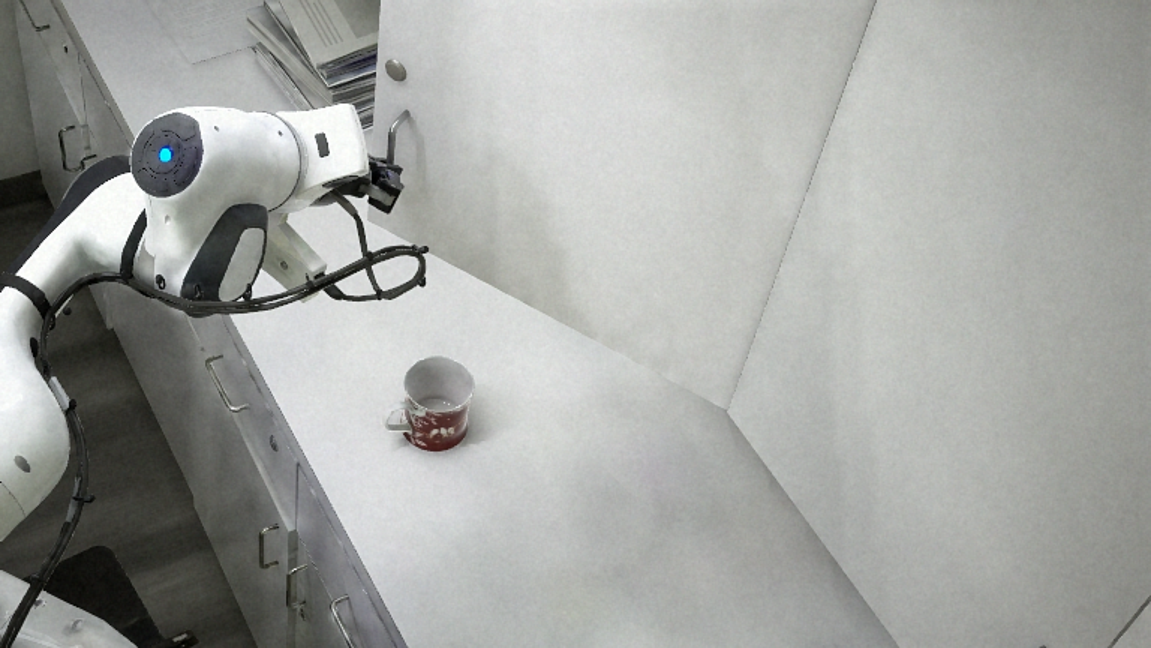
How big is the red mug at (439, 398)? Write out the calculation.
True size ≈ 12.8 cm
Edges: (412, 444), (460, 363)
Size in the image = √((460 - 412)² + (444 - 363)²) = 94 px
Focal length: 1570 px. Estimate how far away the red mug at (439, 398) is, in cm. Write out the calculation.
Distance = focal length · true size / size in the image = 1570 · 12.8 / 94 = 213.8 cm
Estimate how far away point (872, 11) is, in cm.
121.1
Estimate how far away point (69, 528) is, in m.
1.238
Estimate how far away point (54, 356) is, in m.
3.166
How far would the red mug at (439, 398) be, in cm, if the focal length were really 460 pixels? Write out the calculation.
Distance = focal length · true size / size in the image = 460 · 12.8 / 94 = 62.6 cm
